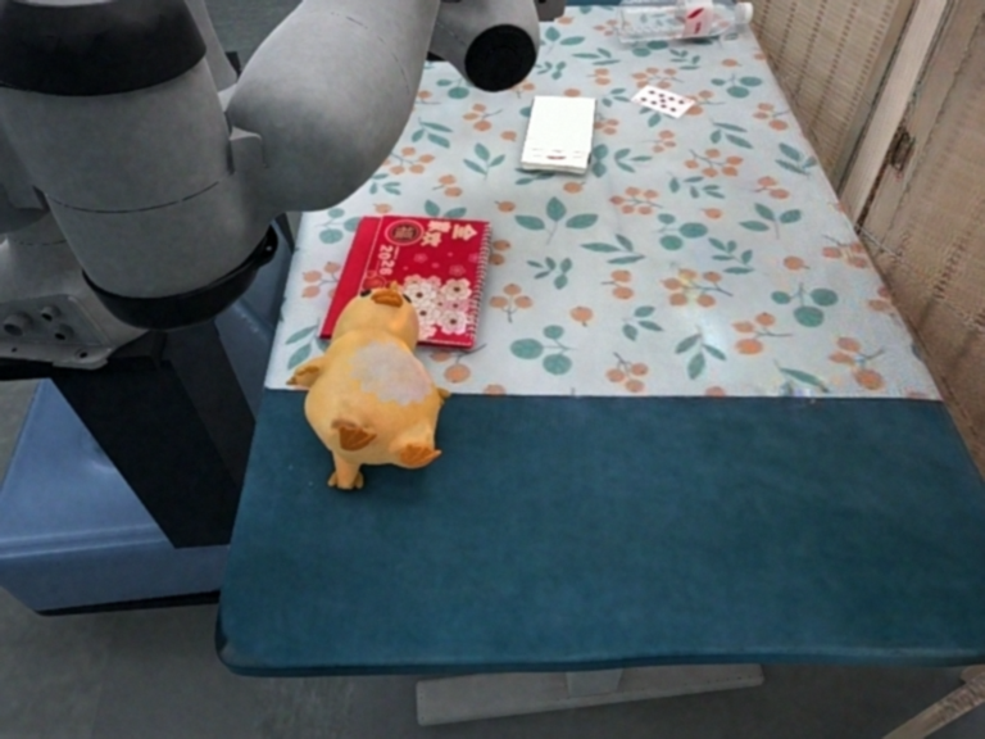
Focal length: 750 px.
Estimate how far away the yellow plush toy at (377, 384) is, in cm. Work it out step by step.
Real span ≈ 12.0 cm
Edge pixels: (306, 414), (424, 365)
Span in pixels = √((424 − 306)² + (414 − 365)²) = 128 px
Depth = focal length × real span ÷ span in pixels = 750 × 12.0 ÷ 128 = 70.3 cm
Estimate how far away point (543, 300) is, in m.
0.895
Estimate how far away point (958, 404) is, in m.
1.011
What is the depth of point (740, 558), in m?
0.680
